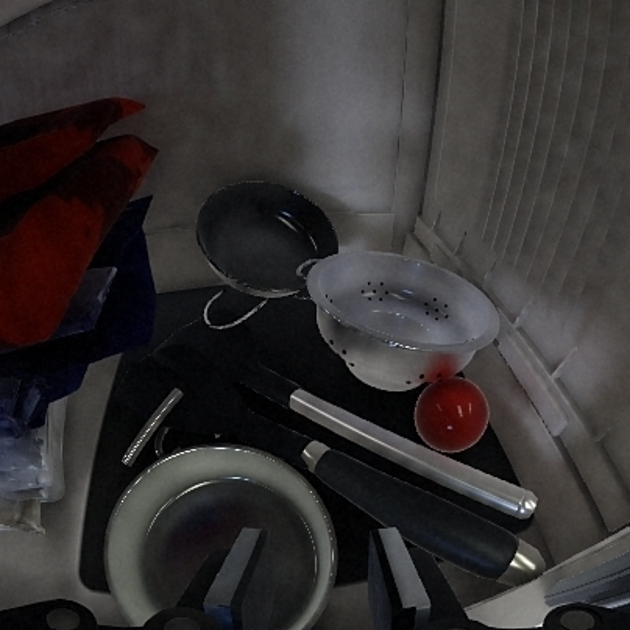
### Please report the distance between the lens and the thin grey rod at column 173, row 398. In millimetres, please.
159 mm or so.

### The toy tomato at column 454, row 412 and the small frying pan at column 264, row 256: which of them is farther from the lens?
Farther: the small frying pan

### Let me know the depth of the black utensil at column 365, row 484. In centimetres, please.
Maybe 12.0 cm.

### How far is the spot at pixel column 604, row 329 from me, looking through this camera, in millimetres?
I'd say 104 mm.

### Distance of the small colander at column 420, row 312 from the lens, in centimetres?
It's about 21.3 cm away.

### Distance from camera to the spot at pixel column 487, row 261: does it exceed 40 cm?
no

